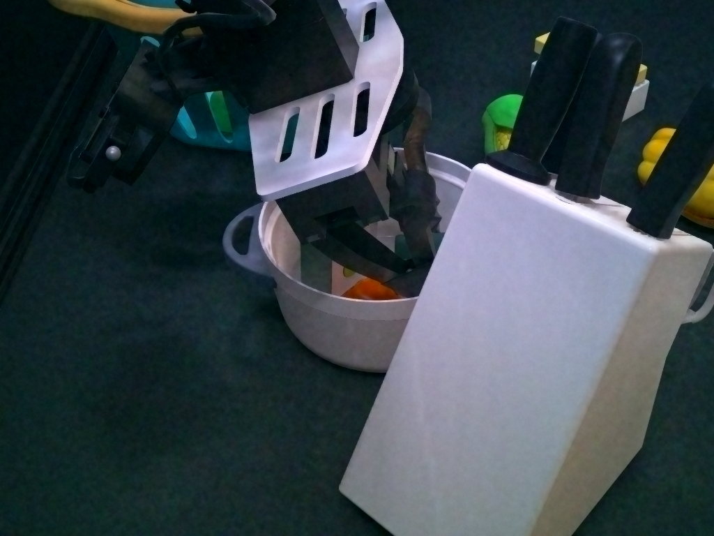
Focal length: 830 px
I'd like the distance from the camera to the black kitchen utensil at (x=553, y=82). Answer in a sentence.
The black kitchen utensil at (x=553, y=82) lies at roughly 0.272 meters from the camera.

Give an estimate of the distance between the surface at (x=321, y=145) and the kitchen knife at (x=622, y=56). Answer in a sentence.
The actual distance between the surface at (x=321, y=145) and the kitchen knife at (x=622, y=56) is close to 0.121 meters.

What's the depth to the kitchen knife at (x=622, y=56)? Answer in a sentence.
The z-distance from the camera to the kitchen knife at (x=622, y=56) is 0.261 meters.

